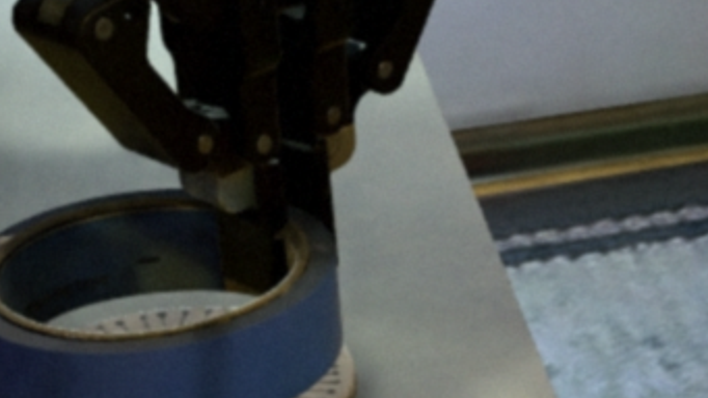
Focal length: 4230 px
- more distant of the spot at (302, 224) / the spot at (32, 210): spot at (32, 210)
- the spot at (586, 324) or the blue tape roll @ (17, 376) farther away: spot at (586, 324)
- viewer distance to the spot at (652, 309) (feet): 9.7
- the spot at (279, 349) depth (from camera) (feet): 3.4
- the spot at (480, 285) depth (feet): 4.0
